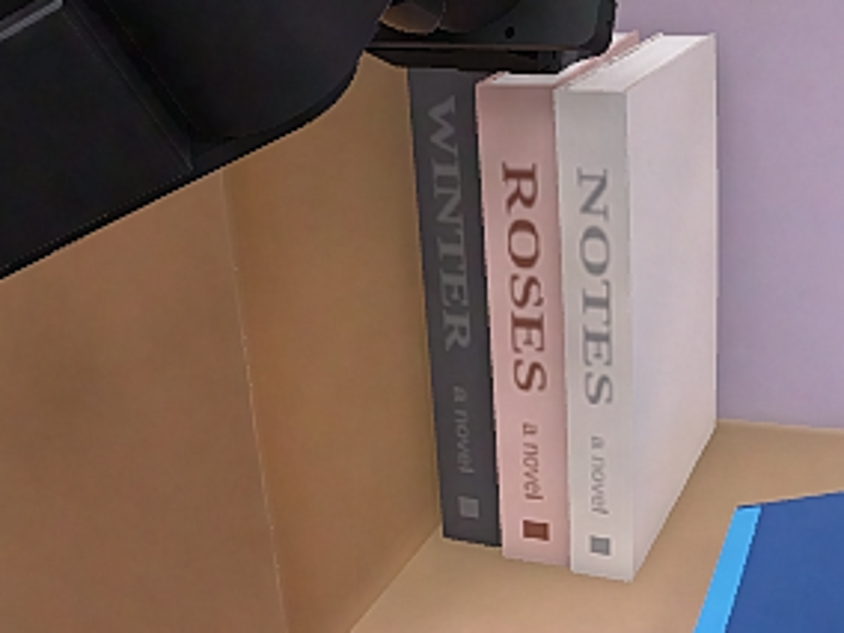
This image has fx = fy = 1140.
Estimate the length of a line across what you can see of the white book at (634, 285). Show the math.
Real size: about 24.9 cm
Endpoints: (634, 48), (634, 576)
Apparent size = 576 - 48 = 528 px
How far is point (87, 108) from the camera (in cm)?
27.2
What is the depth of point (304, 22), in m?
0.277
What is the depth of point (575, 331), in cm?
48.9
